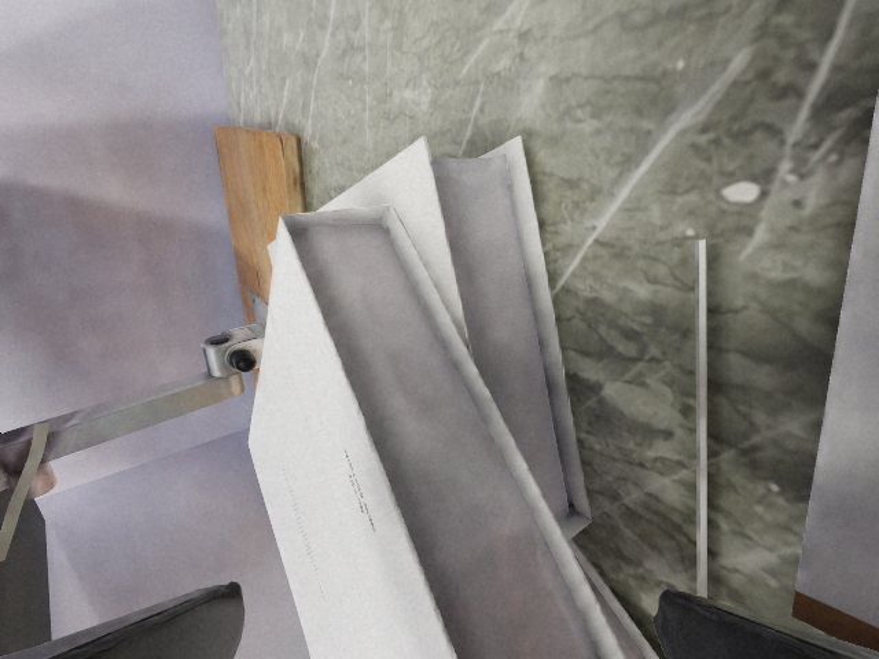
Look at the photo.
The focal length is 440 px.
| the hex key L/R of the jaws | Right. |
| the point at (551, 84) L/R of the jaws | Right. |
| the point at (525, 596) L/R of the jaws | Right. |
| the point at (732, 151) L/R of the jaws | Right. |
